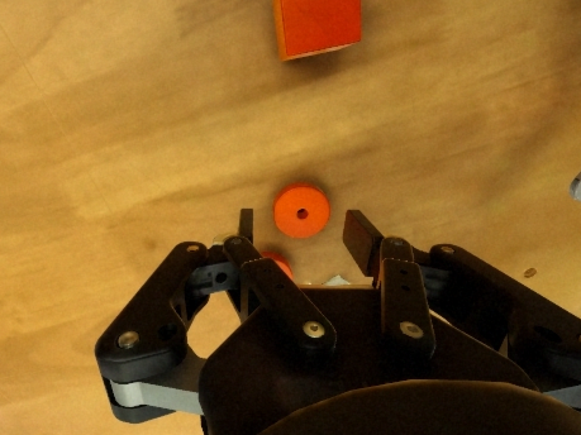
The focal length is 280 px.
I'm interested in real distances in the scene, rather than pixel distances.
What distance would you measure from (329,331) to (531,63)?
19.3 centimetres

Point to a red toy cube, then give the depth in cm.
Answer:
[317, 13], 11.9 cm

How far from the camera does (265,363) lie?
0.234 feet

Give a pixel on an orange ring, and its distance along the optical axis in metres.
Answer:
(320, 216), 0.188 metres

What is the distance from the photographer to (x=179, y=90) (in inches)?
5.98

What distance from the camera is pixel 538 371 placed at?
0.292 ft

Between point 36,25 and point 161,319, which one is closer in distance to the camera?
point 161,319

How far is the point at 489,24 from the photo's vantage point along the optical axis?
0.536 ft

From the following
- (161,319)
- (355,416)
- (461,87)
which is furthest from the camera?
(461,87)

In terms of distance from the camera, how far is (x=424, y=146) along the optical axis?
0.188 meters

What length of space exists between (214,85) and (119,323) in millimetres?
132

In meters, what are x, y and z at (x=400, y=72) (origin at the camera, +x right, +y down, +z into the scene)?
(0.059, -0.081, 0.167)

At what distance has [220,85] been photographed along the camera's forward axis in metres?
0.154

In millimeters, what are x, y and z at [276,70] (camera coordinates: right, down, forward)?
(-10, -82, 156)

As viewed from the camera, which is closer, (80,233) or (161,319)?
(161,319)

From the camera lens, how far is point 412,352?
75 mm

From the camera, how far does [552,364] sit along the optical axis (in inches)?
3.43

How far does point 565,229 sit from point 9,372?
47.0cm

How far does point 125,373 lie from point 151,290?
0.026 meters
